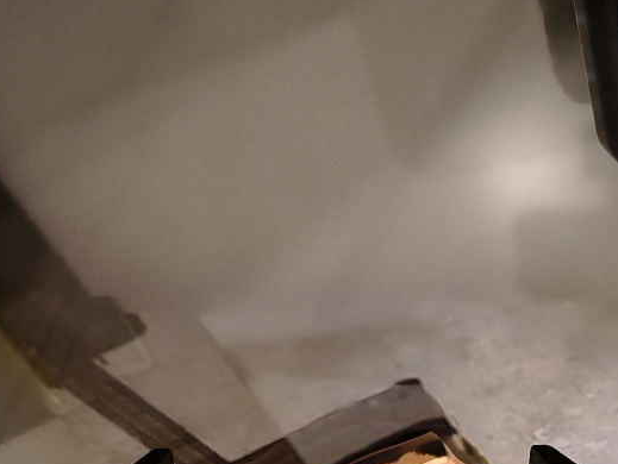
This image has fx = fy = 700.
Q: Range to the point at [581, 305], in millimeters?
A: Looks like 607 mm.
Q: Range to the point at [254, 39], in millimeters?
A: Looks like 534 mm.
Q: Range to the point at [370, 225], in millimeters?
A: Looks like 591 mm.
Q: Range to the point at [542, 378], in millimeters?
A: Looks like 642 mm.
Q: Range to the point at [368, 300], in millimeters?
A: Looks like 622 mm.
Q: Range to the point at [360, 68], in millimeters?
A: Looks like 536 mm.
